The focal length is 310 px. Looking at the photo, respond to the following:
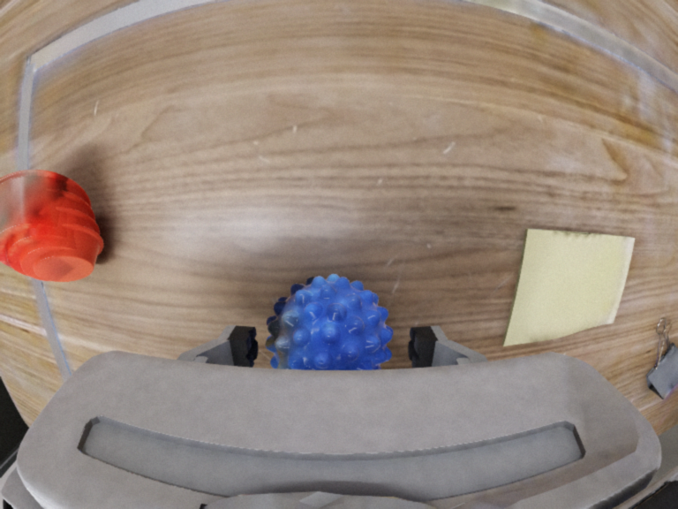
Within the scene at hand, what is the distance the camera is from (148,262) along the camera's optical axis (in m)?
0.17

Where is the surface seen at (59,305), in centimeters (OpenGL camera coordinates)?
(-23.8, -4.3, -18.4)

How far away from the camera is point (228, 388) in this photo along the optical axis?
0.09m

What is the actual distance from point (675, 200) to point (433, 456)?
0.31 m

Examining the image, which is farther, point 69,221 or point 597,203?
point 597,203

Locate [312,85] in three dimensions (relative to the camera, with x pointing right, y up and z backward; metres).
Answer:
(-0.014, 0.089, -0.146)

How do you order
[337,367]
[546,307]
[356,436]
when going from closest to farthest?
[356,436]
[337,367]
[546,307]

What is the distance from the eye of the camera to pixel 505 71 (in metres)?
0.14

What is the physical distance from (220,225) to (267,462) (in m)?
0.13

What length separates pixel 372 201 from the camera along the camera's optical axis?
0.16 meters

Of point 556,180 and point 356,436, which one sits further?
point 556,180

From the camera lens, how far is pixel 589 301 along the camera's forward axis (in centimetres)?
17.2

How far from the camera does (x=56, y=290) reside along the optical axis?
18.0 cm

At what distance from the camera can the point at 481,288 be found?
0.17 metres

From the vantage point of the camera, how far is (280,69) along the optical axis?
0.14m

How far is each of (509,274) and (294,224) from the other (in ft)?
0.44

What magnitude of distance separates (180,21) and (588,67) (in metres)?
0.27
